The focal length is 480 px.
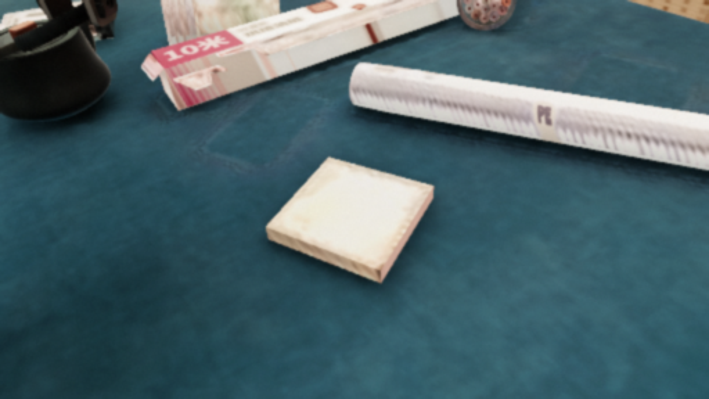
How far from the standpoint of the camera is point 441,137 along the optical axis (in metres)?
0.370

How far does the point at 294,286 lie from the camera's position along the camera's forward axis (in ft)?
0.894

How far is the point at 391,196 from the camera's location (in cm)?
30.6

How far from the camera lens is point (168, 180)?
34.9cm

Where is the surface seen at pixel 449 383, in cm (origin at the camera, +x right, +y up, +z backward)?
(4.4, -8.6, -22.6)

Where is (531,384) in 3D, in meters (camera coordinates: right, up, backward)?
(0.082, -0.086, -0.223)

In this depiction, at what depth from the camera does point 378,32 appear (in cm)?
49.2

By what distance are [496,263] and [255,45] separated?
279 millimetres

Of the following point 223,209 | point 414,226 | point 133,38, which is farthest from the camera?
point 133,38

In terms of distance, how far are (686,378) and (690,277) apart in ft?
0.213

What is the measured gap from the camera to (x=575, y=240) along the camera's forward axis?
28.7 centimetres

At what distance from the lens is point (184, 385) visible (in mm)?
231

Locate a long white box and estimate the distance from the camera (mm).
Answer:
[215,63], 413 mm

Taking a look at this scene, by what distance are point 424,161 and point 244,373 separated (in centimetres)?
19.2

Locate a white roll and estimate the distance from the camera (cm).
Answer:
(641, 128), 31.7 cm

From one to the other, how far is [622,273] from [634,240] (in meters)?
0.030

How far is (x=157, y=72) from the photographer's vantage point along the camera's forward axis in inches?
15.56

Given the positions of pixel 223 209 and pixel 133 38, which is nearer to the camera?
pixel 223 209

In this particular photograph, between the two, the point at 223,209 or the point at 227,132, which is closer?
the point at 223,209
